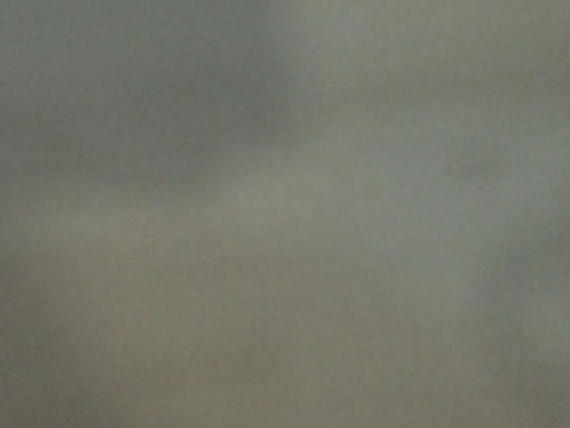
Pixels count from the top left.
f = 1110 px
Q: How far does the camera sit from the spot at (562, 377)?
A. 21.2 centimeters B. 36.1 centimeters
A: A
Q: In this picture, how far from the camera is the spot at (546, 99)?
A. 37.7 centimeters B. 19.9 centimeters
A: B
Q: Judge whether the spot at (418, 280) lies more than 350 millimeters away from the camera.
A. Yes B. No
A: B
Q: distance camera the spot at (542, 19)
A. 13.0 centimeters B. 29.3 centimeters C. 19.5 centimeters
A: C
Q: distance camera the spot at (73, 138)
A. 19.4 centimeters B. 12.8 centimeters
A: A
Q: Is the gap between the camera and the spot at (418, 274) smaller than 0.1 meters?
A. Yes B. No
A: B
